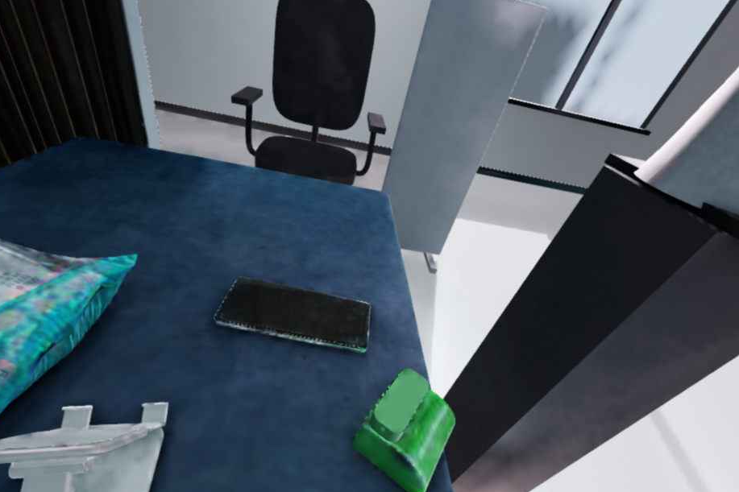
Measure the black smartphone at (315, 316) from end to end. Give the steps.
True span ~ 16.0 cm
Edges: (224, 299), (368, 327)
Span in pixels = sqrt((368 - 224)**2 + (327 - 299)**2) = 147 px
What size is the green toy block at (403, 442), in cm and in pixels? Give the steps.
True span ~ 7.3 cm
Edges: (383, 471), (438, 395)
Span in pixels = sqrt((438 - 383)**2 + (471 - 395)**2) = 94 px
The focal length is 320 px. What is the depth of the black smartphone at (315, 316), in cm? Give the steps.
Depth = focal length * true span / span in pixels = 320 * 16.0 / 147 = 34.8 cm
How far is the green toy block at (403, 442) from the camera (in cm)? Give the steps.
Depth = focal length * true span / span in pixels = 320 * 7.3 / 94 = 24.9 cm
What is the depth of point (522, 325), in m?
0.425
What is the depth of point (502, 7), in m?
1.216
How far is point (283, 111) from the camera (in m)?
1.623
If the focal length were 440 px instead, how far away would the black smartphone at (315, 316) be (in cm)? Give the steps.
Depth = focal length * true span / span in pixels = 440 * 16.0 / 147 = 47.9 cm
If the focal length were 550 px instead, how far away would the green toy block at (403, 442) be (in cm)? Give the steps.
Depth = focal length * true span / span in pixels = 550 * 7.3 / 94 = 42.7 cm
